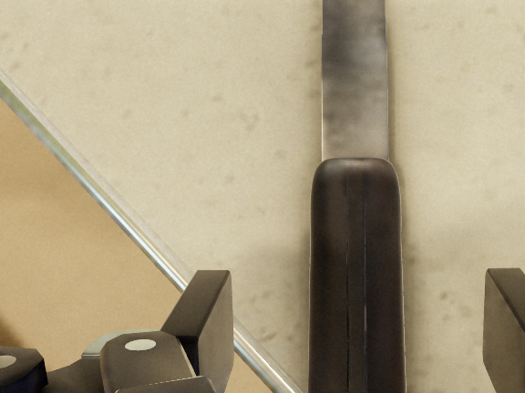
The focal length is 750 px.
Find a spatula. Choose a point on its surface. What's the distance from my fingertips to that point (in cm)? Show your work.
Where the fingertips would meet: pixel (358, 310), depth ≈ 16.2 cm
Spatula: pixel (357, 237), depth ≈ 21.7 cm
Forward = object depth - fingertip depth = 21.7 - 16.2 = 5.5 cm
Right of the fingertips ≈ 0.1 cm
Down from the fingertips ≈ -1.3 cm
Total distance = √(forward² + right² + down²) = √(5.5² + 0.1² + (-1.3)²) = 5.7 cm
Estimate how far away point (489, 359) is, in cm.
15.2
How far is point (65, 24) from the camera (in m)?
0.249
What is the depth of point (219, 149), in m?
0.242
